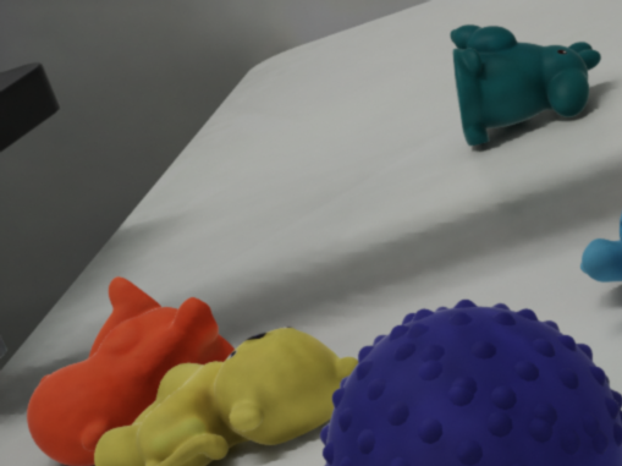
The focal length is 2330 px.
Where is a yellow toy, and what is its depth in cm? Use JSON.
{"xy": [174, 433], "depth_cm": 83.3}
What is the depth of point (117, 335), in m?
0.910
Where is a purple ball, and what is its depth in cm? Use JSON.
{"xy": [408, 447], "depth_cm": 59.9}
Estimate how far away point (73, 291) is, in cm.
117.2
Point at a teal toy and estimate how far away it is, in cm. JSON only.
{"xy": [493, 77], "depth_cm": 112.3}
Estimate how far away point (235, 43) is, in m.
1.595
